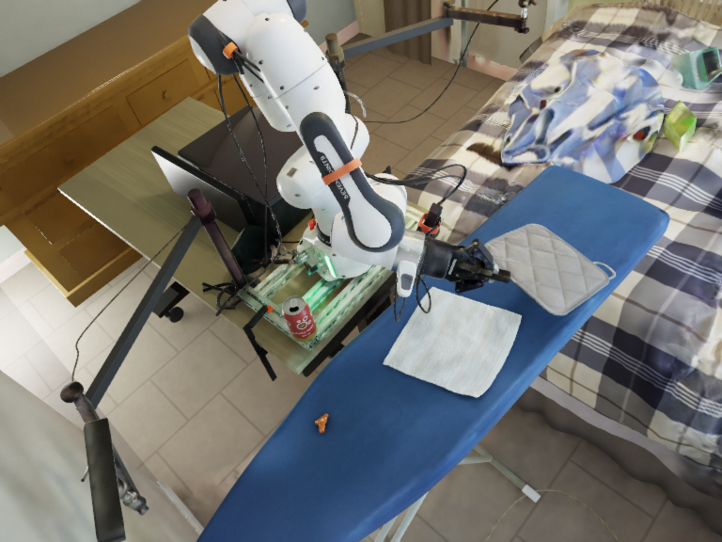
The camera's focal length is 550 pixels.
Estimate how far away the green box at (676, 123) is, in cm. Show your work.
Real size ≈ 9.5 cm
Edge pixels: (666, 115), (691, 135)
Size in the image = √((691 - 666)² + (135 - 115)²) = 32 px
Depth = focal length · real size / size in the image = 550 · 9.5 / 32 = 163.3 cm
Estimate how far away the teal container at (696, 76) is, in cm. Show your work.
Real size ≈ 12.9 cm
Edge pixels: (694, 50), (701, 90)
Size in the image = √((701 - 694)² + (90 - 50)²) = 41 px
Depth = focal length · real size / size in the image = 550 · 12.9 / 41 = 173.0 cm
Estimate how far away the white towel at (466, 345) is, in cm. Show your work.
Real size ≈ 23.0 cm
Edge pixels: (407, 323), (504, 360)
Size in the image = √((504 - 407)² + (360 - 323)²) = 104 px
Depth = focal length · real size / size in the image = 550 · 23.0 / 104 = 121.6 cm
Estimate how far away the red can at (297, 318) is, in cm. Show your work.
Real size ≈ 6.4 cm
Edge pixels: (286, 324), (312, 313)
Size in the image = √((312 - 286)² + (324 - 313)²) = 28 px
Depth = focal length · real size / size in the image = 550 · 6.4 / 28 = 125.7 cm
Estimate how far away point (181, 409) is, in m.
2.223
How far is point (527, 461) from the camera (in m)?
1.898
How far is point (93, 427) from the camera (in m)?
0.786
